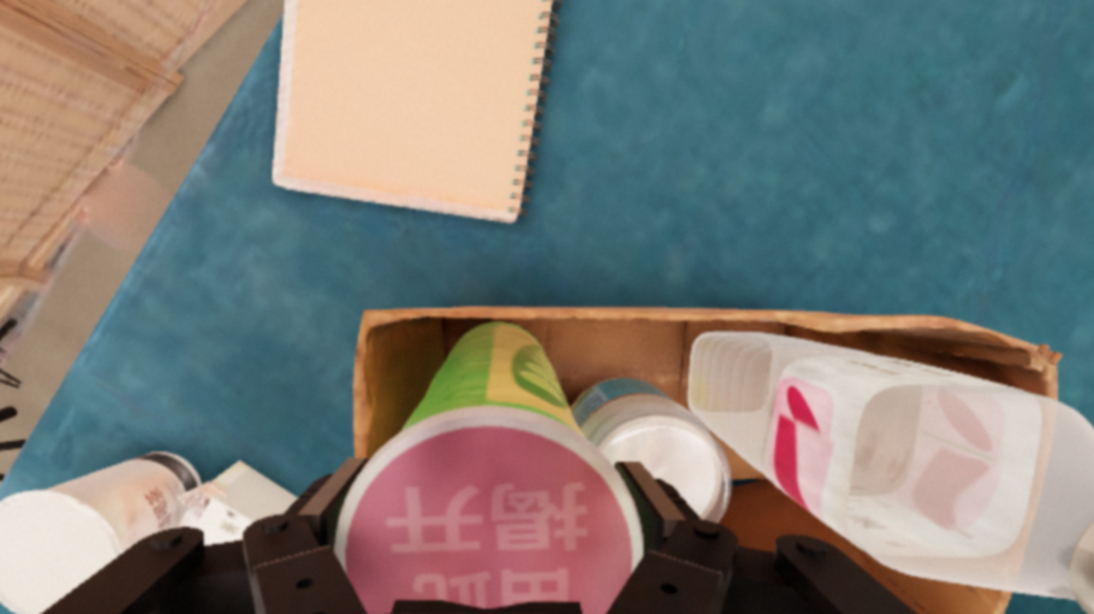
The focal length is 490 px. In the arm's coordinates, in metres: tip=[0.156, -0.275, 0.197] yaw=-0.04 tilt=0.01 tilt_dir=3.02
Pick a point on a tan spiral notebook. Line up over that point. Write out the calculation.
Tan spiral notebook: pixel (471, 53)
Spot straight below the gripper: (501, 374)
Gap right in the image ≈ -0.020 m
Gap up in the image ≈ 0.187 m
Image right, in the arm's axes = (cos(yaw), sin(yaw)) = (cos(-0.04), sin(-0.04)) = (0.999, -0.040)
Image up, in the arm's axes = (-sin(yaw), cos(yaw)) = (0.040, 0.999)
Move = gap right × image right + gap up × image up = -0.020 × (0.999, -0.040) + 0.187 × (0.040, 0.999) = (-0.013, 0.188) m
New position = tip + move = (0.156, -0.275) + (-0.013, 0.188) = (0.143, -0.087) m
Length of the move = √((-0.013)² + 0.188²) = 0.188 m
Lined up already (within 0.02 m)? 0.188 ≥ 0.02, so no
